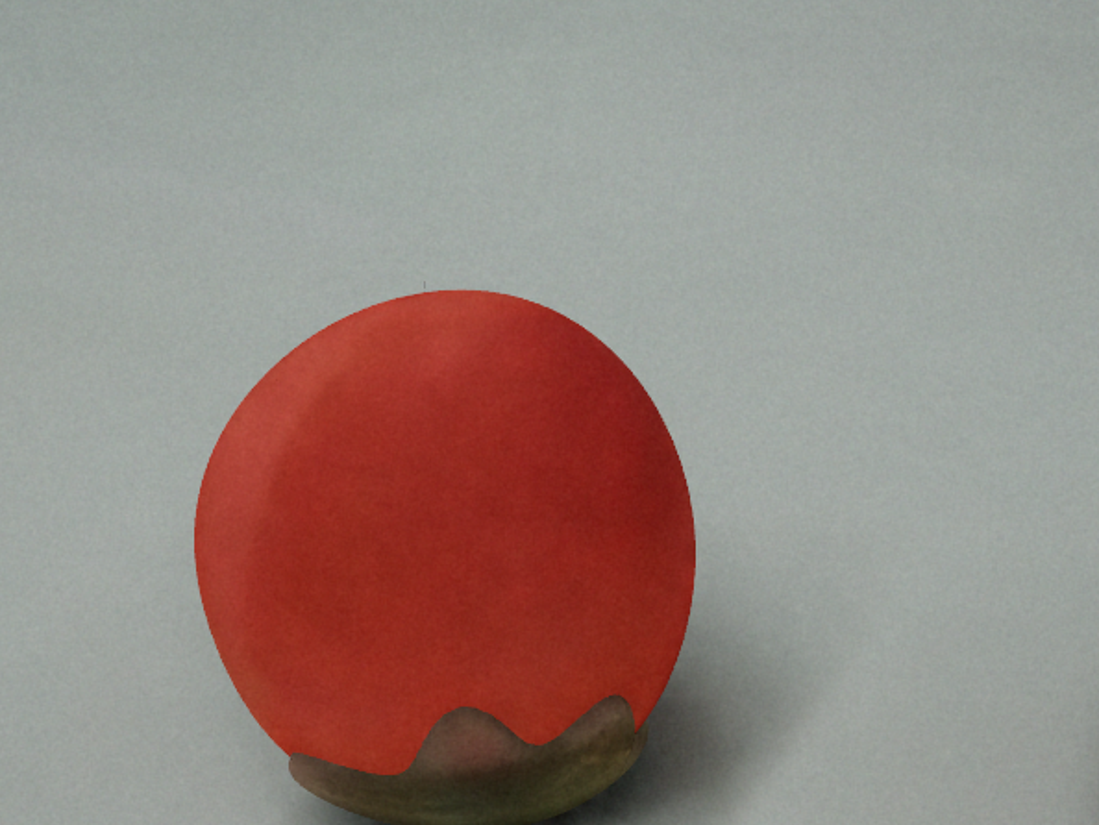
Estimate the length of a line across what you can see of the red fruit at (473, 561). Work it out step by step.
True span ≈ 5.1 cm
Endpoints: (194, 561), (695, 561)
Span in the image = 695 − 194 = 501 px
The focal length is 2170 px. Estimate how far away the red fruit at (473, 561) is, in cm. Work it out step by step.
Depth = focal length × true span / span in the image = 2170 × 5.1 / 501 = 22.1 cm
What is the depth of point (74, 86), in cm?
45.4
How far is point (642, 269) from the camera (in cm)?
35.0
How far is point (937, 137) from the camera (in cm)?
38.6
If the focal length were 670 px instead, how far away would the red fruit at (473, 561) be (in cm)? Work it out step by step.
Depth = focal length × true span / span in the image = 670 × 5.1 / 501 = 6.8 cm
